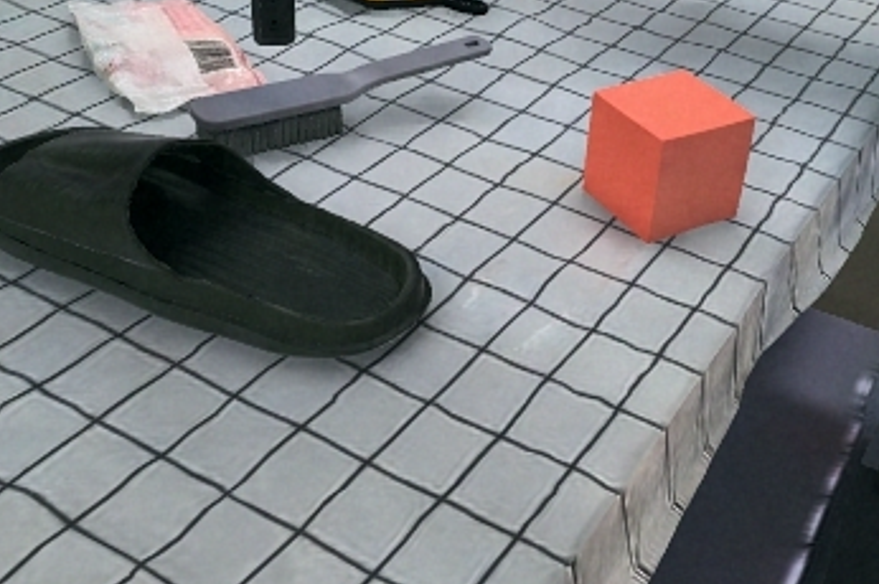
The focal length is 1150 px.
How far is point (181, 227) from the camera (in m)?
0.621
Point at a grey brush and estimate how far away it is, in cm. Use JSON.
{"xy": [316, 110], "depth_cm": 72.5}
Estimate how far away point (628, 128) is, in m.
0.656
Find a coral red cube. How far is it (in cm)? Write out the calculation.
Position in the image: (694, 135)
Endpoints: (587, 147), (746, 167)
Apparent span = √((746 - 587)² + (167 - 147)²) = 160 px
Physical span ≈ 9.5 cm
Depth = focal length · physical span / apparent span = 1150 · 9.5 / 160 = 68.3 cm
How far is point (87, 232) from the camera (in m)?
0.566
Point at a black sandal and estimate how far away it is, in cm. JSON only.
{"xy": [133, 239], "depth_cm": 55.3}
